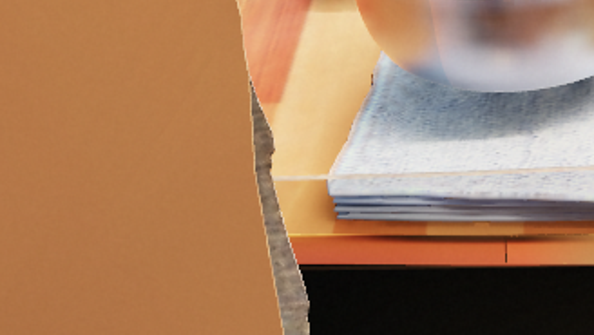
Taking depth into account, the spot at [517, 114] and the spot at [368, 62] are 86 millimeters apart.
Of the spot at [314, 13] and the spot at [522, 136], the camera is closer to the spot at [522, 136].
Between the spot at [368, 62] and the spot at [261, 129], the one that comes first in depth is the spot at [261, 129].
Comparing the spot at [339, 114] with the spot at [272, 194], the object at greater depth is the spot at [339, 114].
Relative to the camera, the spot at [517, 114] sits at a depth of 461 millimeters.
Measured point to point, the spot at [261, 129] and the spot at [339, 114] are 130 millimeters apart.
